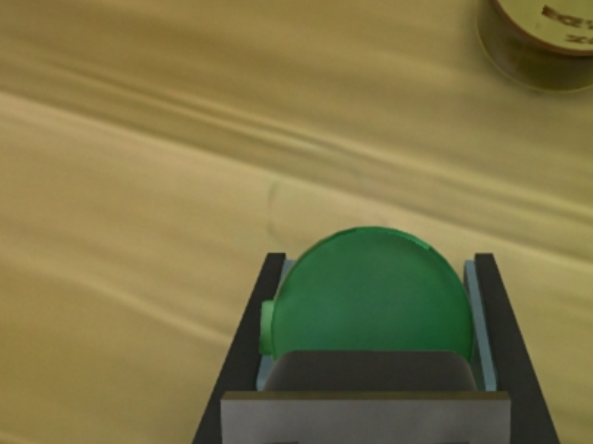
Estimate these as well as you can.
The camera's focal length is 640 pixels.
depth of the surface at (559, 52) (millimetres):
193
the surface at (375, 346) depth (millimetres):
107
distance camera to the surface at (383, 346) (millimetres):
107
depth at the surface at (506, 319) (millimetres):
124
